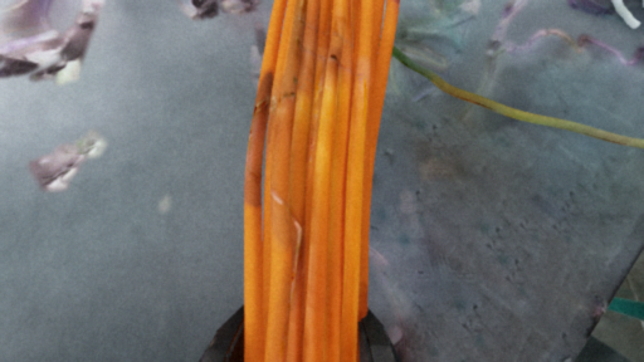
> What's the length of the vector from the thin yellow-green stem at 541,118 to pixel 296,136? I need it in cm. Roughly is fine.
~19cm
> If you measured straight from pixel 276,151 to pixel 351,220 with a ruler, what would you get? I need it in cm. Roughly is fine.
~4cm
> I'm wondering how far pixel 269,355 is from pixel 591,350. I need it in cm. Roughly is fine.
~40cm
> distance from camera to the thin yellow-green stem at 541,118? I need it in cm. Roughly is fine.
~19cm
